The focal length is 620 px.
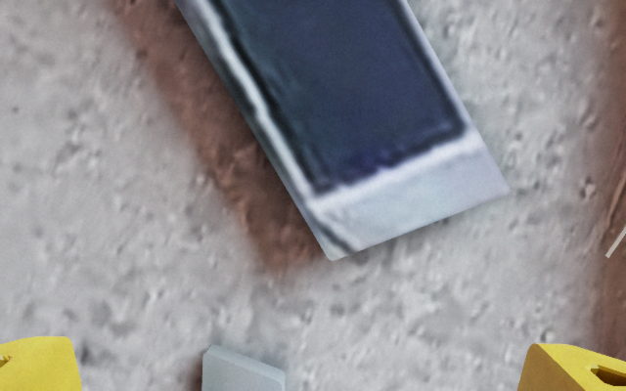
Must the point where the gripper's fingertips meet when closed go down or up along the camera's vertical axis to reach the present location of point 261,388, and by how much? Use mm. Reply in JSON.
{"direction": "down", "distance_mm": 23}

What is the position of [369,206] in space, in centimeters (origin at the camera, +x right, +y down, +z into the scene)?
(1.3, 0.3, 14.1)

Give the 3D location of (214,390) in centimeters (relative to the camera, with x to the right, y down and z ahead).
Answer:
(-2.5, 5.0, 15.9)

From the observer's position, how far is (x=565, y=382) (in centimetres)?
8.0

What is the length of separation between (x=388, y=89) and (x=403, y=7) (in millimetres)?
18

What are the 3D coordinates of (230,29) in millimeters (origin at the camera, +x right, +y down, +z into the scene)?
(-18, -37, 139)

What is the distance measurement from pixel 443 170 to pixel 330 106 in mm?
29

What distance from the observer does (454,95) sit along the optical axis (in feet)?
0.45

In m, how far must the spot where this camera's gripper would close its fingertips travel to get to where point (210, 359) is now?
0.07

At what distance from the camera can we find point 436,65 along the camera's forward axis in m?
0.14

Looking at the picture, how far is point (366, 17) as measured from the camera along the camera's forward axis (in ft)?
0.45

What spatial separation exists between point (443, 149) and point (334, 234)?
0.03 metres

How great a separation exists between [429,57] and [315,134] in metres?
0.03

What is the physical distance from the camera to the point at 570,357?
8.4 centimetres

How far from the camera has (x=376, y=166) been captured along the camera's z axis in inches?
5.51

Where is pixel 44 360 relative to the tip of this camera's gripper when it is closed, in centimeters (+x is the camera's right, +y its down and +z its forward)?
(-3.3, -0.4, -1.0)

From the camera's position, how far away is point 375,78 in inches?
5.46

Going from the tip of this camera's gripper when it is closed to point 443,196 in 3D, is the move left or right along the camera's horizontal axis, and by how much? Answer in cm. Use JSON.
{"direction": "right", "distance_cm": 3.2}

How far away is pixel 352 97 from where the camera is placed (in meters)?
0.14

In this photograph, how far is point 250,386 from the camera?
15.8 centimetres
